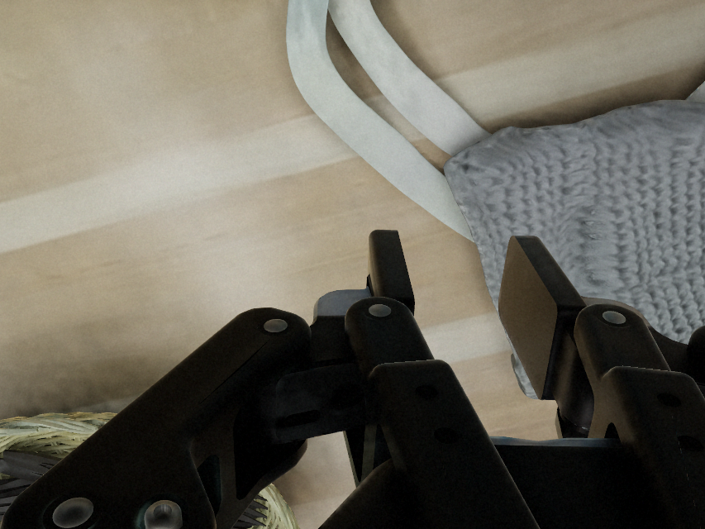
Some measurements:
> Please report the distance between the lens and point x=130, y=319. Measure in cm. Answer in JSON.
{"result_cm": 38.8}
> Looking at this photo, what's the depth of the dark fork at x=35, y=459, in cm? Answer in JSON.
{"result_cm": 41.0}
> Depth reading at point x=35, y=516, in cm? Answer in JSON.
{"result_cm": 7.7}
